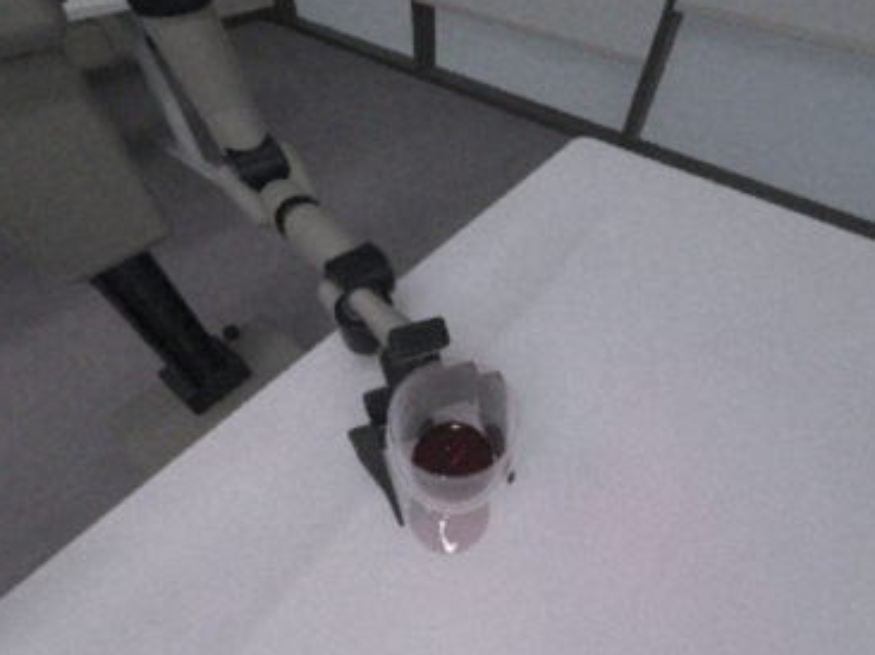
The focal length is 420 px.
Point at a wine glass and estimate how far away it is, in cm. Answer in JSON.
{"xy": [443, 431], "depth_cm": 30.6}
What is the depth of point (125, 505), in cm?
37.4
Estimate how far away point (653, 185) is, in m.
0.738
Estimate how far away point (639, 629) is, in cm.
33.0
